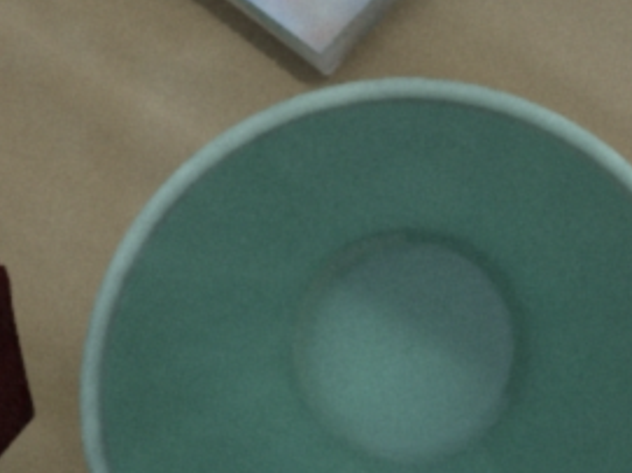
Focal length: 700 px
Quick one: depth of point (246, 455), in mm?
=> 124 millimetres.
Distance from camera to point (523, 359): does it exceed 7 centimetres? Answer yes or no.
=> yes
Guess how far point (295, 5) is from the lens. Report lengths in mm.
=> 170 millimetres or so.
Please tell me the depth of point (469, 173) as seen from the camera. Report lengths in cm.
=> About 11 centimetres.
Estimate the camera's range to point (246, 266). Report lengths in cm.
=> Looks like 12 centimetres.
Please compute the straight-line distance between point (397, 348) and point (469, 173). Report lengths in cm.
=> About 8 centimetres.
